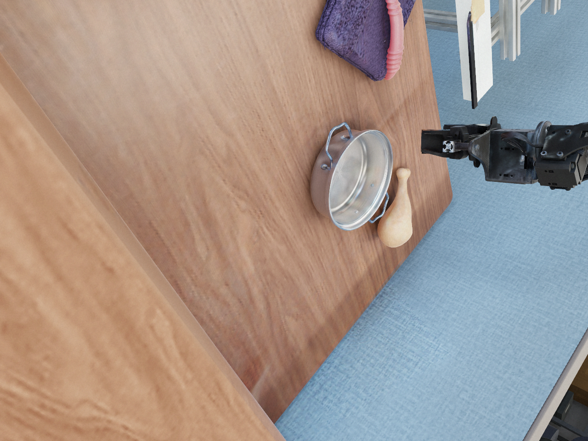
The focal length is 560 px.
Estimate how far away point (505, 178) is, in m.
0.51
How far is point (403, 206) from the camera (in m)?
0.62
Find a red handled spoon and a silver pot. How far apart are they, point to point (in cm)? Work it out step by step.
Red handled spoon: pixel (398, 22), depth: about 49.0 cm
Silver pot: pixel (363, 183), depth: about 57.9 cm
Gap across the image: about 13.5 cm
Depth gap = 57.9 - 49.0 = 8.9 cm
Total distance = sqrt(gap across the image^2 + depth gap^2) = sqrt(13.5^2 + 8.9^2) = 16.2 cm
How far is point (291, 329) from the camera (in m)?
0.58
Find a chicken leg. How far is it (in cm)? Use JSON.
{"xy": [392, 219], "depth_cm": 61.1}
